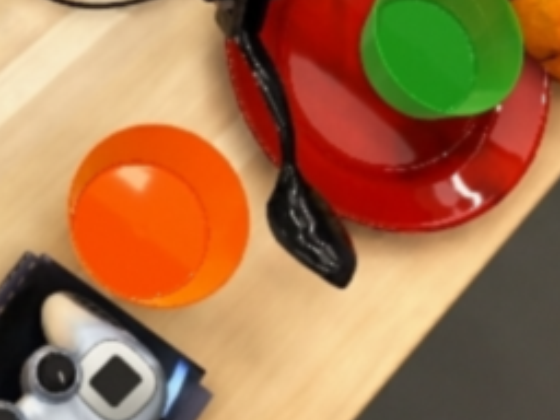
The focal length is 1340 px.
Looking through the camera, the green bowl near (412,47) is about 99.1cm away.
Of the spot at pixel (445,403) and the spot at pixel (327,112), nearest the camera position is the spot at pixel (327,112).
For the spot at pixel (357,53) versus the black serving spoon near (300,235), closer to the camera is the black serving spoon near (300,235).
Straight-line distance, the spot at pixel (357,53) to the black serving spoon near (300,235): 20.2cm.
